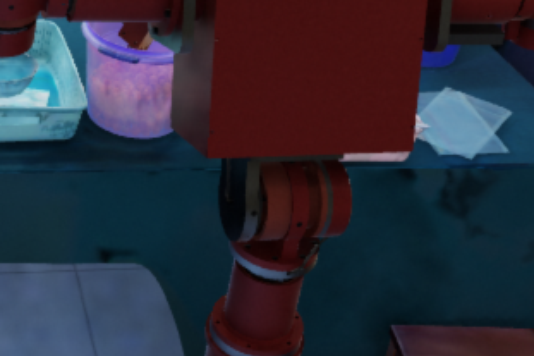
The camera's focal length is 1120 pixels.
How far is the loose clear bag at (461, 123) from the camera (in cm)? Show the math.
Physical size: about 13.4 cm
Edges: (424, 109), (492, 135)
Apparent size = sqrt((492 - 424)^2 + (135 - 109)^2) = 73 px
Depth = focal length * physical size / apparent size = 1120 * 13.4 / 73 = 205.6 cm
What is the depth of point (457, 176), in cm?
199.1
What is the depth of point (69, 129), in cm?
187.4
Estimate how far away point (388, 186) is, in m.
1.97
